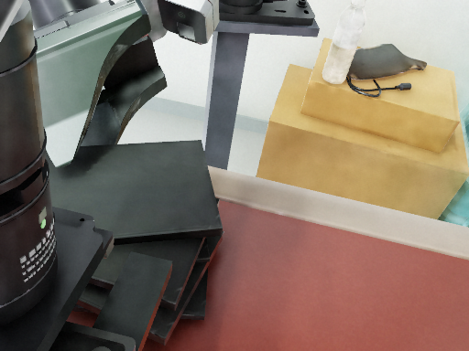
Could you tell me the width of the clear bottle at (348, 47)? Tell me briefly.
The clear bottle at (348, 47) is roughly 0.059 meters across.
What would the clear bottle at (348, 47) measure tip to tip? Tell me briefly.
Physically, the clear bottle at (348, 47) is about 0.189 meters in length.
